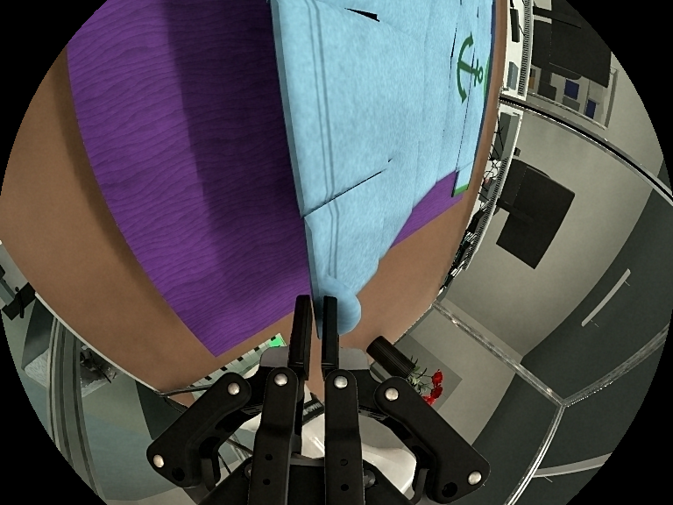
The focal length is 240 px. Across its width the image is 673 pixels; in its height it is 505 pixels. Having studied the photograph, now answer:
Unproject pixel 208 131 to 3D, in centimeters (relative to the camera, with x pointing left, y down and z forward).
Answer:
(6.6, -6.2, 9.7)

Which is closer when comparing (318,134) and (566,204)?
(318,134)

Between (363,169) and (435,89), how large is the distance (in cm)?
13.8

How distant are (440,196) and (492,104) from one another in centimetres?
58.7

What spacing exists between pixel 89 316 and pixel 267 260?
0.250 metres

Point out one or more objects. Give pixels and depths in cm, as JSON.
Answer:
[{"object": "black vase", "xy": [379, 352], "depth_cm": 85.6}]

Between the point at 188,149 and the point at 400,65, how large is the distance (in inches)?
5.00

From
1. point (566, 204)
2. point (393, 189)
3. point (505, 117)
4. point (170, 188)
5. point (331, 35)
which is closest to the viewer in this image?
point (331, 35)

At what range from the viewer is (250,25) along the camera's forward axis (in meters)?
0.074

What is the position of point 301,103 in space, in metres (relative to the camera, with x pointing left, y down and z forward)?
(0.012, -0.050, 0.067)

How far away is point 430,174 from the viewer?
0.771 ft

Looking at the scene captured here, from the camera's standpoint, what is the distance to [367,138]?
104 mm

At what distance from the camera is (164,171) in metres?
0.092

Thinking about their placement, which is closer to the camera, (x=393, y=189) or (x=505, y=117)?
(x=393, y=189)

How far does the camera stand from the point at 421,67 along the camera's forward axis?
0.128 meters

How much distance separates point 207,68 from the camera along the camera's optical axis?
77 millimetres

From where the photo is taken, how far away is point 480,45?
184mm

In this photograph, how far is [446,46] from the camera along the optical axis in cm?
14.3
